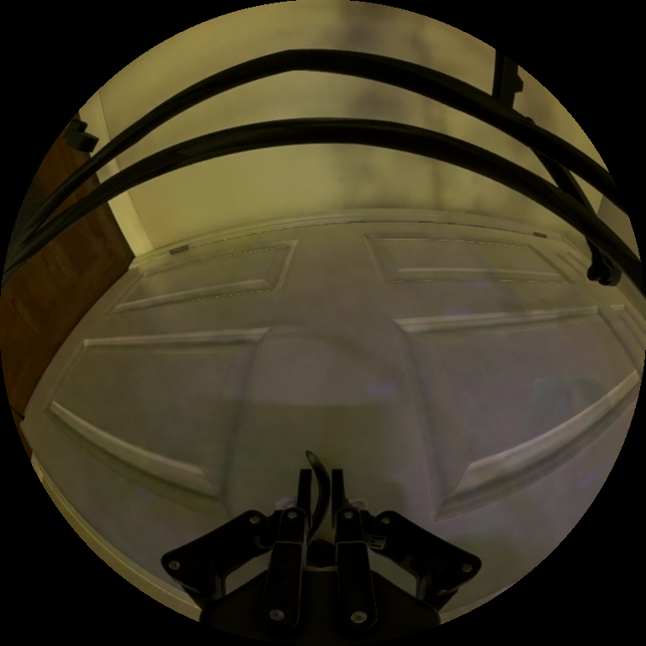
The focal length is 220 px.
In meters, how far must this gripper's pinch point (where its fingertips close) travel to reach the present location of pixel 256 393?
0.134

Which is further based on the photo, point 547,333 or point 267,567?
point 547,333

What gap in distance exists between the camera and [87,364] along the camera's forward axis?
0.954ft

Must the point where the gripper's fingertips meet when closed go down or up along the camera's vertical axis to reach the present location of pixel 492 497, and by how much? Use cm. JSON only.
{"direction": "down", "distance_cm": 5.4}

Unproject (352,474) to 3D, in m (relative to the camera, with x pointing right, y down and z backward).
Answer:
(0.026, 0.132, -0.161)

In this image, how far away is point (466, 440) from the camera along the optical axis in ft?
0.541

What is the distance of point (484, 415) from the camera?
178mm

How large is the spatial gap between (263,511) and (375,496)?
97 millimetres

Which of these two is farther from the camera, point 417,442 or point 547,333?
point 547,333

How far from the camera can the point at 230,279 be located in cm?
44.6

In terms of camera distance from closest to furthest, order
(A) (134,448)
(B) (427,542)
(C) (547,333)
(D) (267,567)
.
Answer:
(B) (427,542) < (D) (267,567) < (A) (134,448) < (C) (547,333)

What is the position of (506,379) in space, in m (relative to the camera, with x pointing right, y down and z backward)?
(0.223, 0.069, -0.200)

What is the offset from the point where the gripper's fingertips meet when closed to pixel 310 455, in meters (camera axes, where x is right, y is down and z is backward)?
(-0.007, -0.017, -0.005)

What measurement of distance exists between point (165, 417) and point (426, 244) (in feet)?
2.009

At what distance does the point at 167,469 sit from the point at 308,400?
0.605ft

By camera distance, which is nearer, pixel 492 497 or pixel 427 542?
pixel 427 542

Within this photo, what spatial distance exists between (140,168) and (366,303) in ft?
1.074

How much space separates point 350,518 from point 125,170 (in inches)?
5.49

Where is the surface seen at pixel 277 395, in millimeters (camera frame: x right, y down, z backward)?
(-49, 79, -230)

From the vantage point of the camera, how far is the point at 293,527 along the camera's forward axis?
0.233 feet

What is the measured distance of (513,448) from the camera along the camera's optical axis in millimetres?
142

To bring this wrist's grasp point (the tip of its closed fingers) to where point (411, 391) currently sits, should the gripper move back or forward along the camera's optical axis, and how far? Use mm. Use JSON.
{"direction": "forward", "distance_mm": 90}

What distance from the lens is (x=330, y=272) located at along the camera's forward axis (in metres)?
0.414

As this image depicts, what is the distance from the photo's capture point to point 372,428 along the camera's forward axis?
0.632 ft

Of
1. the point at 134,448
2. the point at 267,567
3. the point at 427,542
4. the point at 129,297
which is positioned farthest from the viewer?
the point at 129,297

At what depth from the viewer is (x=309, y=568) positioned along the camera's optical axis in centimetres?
5.0

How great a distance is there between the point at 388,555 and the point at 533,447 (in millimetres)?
207
